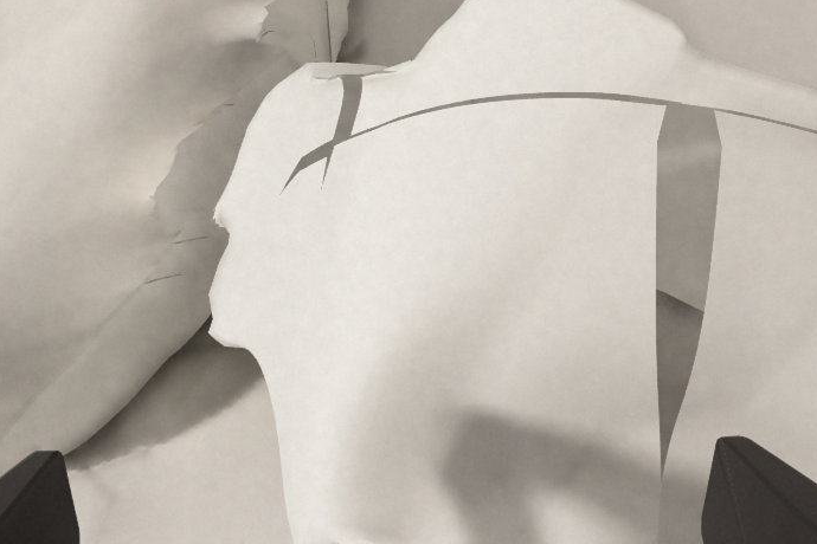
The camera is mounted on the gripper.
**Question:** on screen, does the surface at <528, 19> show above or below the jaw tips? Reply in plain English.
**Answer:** The surface at <528, 19> appears above the jaw tips in the image.

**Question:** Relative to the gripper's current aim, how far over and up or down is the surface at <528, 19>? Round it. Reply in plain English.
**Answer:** Move 0.03 meters right and 0.02 meters up.

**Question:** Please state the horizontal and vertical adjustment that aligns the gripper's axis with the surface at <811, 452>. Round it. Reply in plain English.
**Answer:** It's 0.07 meters right and 0.04 meters down.

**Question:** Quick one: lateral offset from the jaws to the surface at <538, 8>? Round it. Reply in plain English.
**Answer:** Roughly 0.03 meters right for the surface at <538, 8>.

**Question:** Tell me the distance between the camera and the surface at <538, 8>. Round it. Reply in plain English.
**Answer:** The surface at <538, 8> sits about 0.19 meters away.

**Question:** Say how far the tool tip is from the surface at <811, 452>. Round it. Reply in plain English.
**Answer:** 0.09 meters in a straight line.

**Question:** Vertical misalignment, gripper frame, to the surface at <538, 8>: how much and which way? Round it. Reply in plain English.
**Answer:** Jog 0.02 meters up.

